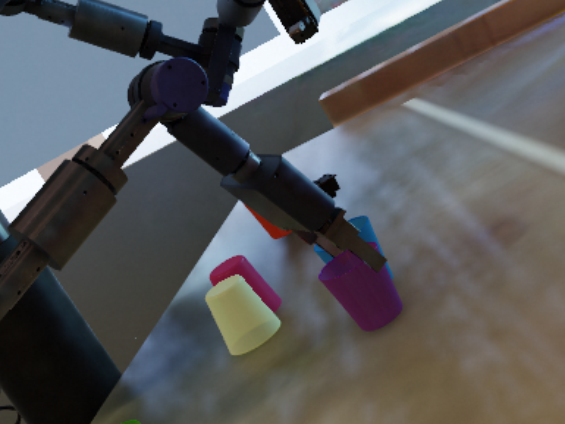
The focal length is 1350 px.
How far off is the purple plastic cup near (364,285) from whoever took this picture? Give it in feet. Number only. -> 5.1
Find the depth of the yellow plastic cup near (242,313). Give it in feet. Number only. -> 5.8
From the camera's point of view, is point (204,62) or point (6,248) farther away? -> point (204,62)
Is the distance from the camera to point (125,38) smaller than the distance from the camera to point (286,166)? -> no
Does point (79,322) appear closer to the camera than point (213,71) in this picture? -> yes
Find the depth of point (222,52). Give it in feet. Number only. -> 7.7
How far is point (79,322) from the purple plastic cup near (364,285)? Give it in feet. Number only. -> 1.9
